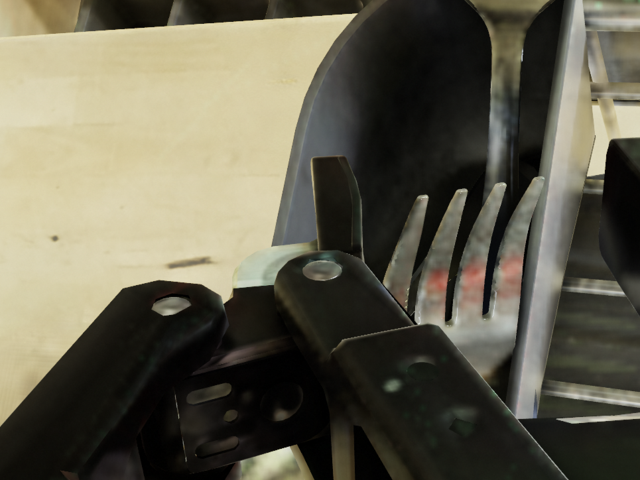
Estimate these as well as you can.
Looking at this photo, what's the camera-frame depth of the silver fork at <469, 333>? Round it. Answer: Roughly 18 centimeters.
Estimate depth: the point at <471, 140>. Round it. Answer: It's about 27 centimeters away.
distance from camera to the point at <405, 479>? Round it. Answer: Roughly 9 centimeters from the viewpoint.
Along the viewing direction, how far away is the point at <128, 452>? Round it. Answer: Maybe 10 centimeters.
